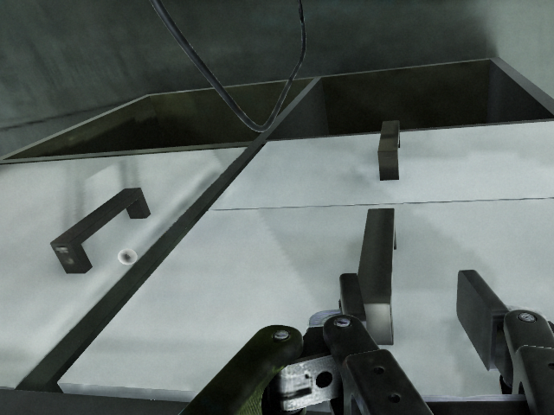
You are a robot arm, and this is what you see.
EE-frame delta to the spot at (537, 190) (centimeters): 11.5 to the right, 1.7 up, 12.6 forward
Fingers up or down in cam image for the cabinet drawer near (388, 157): up
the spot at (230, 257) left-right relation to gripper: left
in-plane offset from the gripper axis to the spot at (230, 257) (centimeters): 9.8 to the left, 2.0 down
